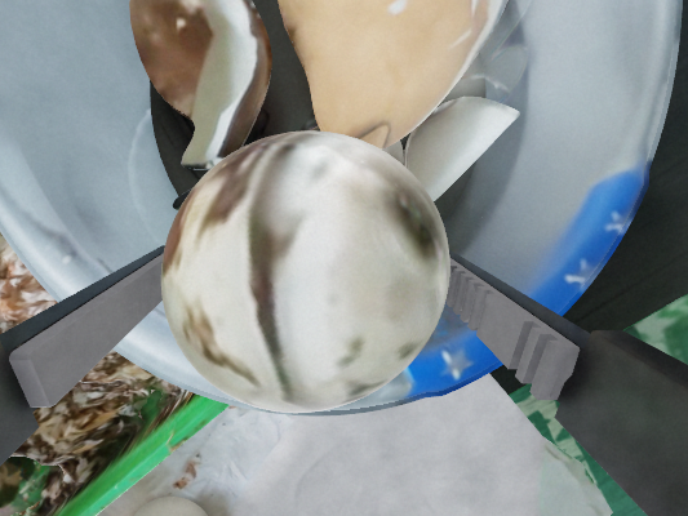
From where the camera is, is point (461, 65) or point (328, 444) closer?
point (461, 65)

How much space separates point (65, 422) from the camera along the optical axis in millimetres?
245

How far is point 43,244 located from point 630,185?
0.310 m

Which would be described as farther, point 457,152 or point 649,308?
point 649,308

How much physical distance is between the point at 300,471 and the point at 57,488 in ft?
0.842

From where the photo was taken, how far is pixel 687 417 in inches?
1.50

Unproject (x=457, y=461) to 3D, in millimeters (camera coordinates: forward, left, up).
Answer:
(331, -129, -238)

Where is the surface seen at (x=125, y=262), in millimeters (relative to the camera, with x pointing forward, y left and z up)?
(151, 131, -3)

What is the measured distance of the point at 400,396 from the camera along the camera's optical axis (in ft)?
0.505

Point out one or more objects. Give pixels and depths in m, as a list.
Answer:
- green tray (115, 483): 0.230 m
- marbled cream ball (289, 270): 0.050 m
- white curved shard (453, 147): 0.205 m

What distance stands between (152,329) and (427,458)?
0.336m

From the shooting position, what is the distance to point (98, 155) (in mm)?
165

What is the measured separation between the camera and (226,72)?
0.558 feet

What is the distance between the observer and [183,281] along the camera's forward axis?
55 mm

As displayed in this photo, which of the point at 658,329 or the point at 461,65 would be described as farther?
the point at 658,329

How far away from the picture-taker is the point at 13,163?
124 millimetres

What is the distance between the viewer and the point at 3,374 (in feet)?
0.120

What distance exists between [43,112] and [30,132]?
1.6 cm
